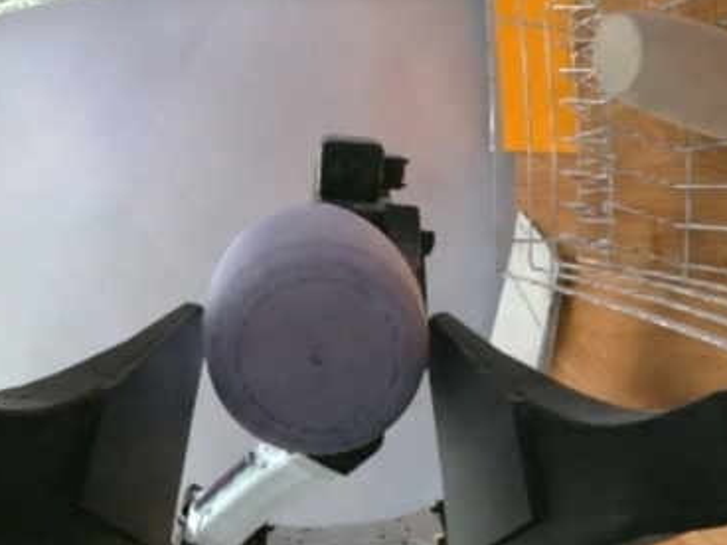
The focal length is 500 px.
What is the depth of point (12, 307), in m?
0.775
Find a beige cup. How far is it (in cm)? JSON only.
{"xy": [680, 77], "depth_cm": 21.1}
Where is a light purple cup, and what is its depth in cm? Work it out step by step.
Location: (275, 328)
Edges: (203, 327), (426, 327)
Size in pixels = 426 - 203 = 223 px
Real size ~ 5.3 cm
Depth = focal length * real size / size in pixels = 500 * 5.3 / 223 = 11.9 cm
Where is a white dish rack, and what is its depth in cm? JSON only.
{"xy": [498, 184], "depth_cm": 47.9}
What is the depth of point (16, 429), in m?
0.057
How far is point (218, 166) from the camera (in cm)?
74.7
